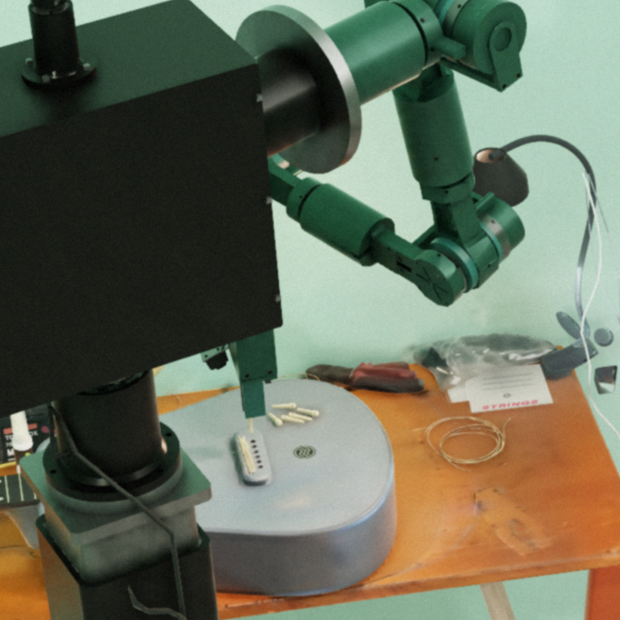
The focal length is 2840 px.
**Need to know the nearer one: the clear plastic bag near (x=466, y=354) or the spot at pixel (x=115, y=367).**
The spot at pixel (x=115, y=367).

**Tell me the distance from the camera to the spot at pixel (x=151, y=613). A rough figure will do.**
Approx. 9 feet.

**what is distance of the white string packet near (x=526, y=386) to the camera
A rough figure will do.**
Approx. 12 feet.

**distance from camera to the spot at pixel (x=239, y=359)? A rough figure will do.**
Approx. 11 feet.

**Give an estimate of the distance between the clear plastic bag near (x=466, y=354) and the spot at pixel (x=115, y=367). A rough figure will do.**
Approx. 3 feet.

